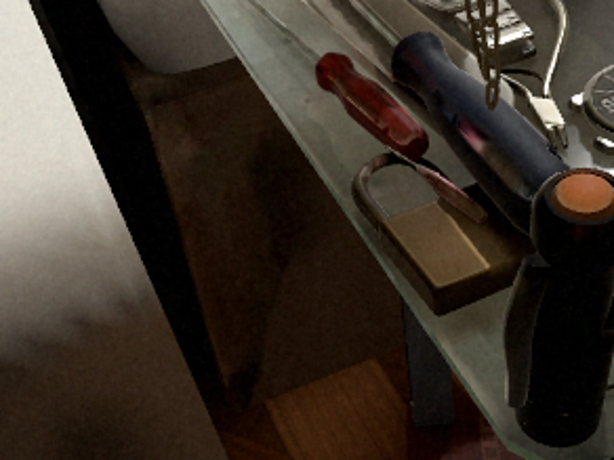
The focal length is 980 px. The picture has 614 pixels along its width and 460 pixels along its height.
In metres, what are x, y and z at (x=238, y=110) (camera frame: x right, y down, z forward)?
(-0.063, -0.110, 0.907)

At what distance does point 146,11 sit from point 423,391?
50.3cm

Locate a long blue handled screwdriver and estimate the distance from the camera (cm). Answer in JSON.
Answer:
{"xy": [484, 135], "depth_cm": 30.0}

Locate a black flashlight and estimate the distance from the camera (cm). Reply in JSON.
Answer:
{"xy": [570, 383], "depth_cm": 23.4}

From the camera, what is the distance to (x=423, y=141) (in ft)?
1.082

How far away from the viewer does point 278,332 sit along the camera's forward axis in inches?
43.53

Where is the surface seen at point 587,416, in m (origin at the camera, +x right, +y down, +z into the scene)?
(0.071, 0.047, 0.247)

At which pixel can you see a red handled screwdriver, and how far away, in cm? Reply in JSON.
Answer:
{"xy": [394, 120], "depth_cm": 33.4}

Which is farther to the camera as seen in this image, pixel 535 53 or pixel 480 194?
pixel 535 53

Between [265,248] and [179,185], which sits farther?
[265,248]

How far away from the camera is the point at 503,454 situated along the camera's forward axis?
3.546ft

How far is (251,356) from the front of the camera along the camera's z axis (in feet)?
3.645

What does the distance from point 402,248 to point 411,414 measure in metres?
0.867

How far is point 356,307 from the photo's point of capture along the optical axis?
1.131m

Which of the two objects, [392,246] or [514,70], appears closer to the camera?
[392,246]

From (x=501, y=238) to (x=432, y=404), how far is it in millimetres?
817

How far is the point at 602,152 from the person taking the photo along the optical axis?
1.091ft

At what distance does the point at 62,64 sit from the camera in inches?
71.65

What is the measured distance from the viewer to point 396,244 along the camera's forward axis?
0.301 meters
